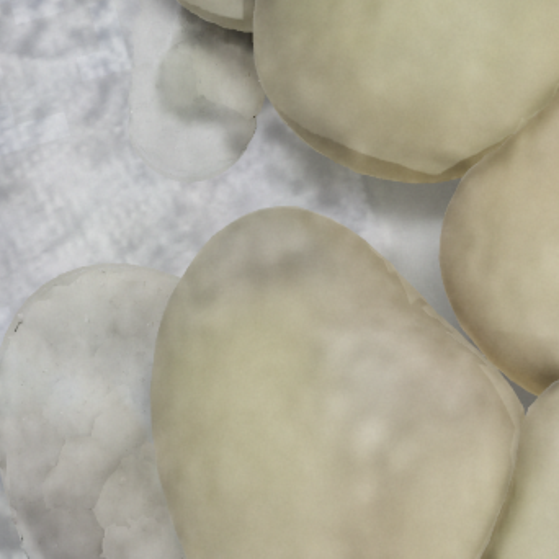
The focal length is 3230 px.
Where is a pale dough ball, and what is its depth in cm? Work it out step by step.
Location: (327, 342)
Endpoints: (150, 382), (508, 382)
Size in pixels = 508 − 150 = 358 px
Real size ≈ 6.2 cm
Distance from the camera = focal length × real size ÷ size in pixels = 3230 × 6.2 ÷ 358 = 55.9 cm
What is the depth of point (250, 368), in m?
0.551
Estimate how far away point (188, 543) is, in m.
0.560
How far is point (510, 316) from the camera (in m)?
0.562
